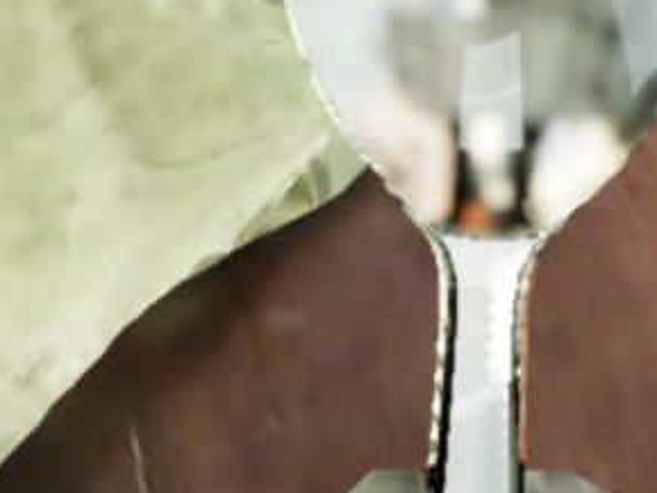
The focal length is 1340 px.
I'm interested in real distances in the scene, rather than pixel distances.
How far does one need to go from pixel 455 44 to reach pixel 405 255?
0.199m

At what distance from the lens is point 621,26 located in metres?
0.085

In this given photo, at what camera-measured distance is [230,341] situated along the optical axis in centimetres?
27.6

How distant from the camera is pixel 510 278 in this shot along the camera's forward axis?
94 millimetres

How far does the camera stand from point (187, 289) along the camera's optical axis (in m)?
0.282

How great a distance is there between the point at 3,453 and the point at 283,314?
0.085m

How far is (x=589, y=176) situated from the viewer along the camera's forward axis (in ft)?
0.294

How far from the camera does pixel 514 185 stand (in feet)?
0.292

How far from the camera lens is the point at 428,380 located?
0.269 m

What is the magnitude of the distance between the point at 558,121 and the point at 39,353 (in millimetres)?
151

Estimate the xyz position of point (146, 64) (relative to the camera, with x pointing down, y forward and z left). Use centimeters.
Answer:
(-3.5, 26.0, 3.5)

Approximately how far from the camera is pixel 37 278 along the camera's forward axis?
233 mm

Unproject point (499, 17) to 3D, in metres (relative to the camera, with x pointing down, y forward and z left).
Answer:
(-0.014, 0.083, -0.011)

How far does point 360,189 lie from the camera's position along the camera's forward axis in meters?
0.291

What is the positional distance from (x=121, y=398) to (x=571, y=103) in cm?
19.8

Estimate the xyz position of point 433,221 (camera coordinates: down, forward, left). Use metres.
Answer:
(-0.002, 0.092, -0.007)
